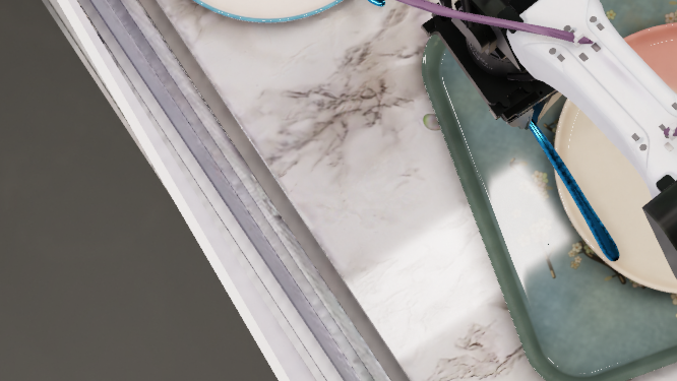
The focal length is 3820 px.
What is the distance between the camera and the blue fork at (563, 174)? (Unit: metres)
2.85 m

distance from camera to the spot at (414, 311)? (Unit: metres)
2.91 m

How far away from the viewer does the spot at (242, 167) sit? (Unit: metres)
2.94 m

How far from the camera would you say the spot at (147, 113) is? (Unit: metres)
2.99 m

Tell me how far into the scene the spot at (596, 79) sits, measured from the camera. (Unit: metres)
2.53 m

